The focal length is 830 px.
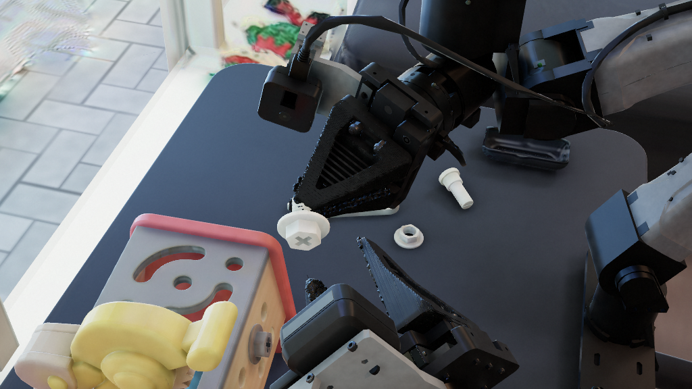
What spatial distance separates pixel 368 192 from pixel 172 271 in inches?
8.61

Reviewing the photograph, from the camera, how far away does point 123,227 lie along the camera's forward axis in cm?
95.9

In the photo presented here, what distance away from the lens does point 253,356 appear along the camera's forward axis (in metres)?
0.693

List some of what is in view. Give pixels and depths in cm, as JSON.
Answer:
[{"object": "white toy bolt", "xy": [293, 227], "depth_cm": 52.9}, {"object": "white toy nut", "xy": [402, 239], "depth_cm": 95.2}, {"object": "grey toy bolt", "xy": [263, 348], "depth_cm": 69.2}]

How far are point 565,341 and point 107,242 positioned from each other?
0.512 meters

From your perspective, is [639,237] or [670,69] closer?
[670,69]

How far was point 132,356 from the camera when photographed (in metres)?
0.511

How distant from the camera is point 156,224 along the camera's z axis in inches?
29.13

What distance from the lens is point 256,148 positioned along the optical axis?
3.508 ft

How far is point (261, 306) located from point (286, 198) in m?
0.295

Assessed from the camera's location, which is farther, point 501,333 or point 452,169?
point 452,169

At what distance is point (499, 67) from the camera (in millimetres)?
645

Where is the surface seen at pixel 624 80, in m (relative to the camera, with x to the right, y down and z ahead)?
(0.205, -0.084, 0.613)

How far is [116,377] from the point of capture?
51.8 cm

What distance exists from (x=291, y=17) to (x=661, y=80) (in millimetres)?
1433

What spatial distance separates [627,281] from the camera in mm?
738

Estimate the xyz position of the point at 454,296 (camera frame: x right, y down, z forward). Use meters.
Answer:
(0.117, 0.110, 0.899)

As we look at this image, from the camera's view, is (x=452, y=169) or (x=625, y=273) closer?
(x=625, y=273)
